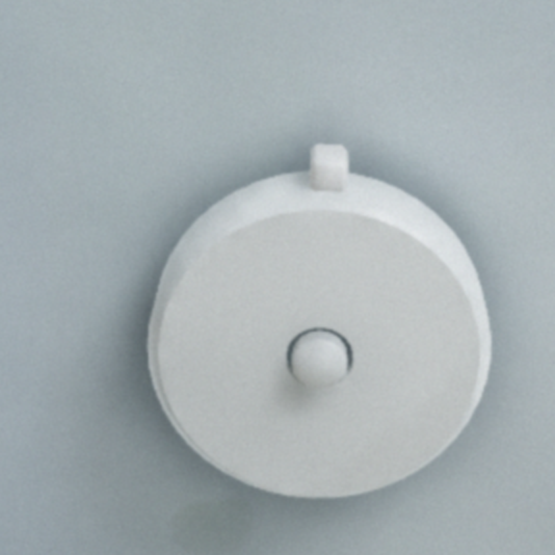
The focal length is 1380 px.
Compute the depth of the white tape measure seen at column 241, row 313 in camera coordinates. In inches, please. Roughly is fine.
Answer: 9 in.
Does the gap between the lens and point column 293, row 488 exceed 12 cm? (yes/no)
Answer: Yes.
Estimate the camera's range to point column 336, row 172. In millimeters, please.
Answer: 219 mm.
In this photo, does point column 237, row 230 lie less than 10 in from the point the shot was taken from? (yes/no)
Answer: Yes.
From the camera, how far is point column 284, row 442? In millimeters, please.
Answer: 237 mm.
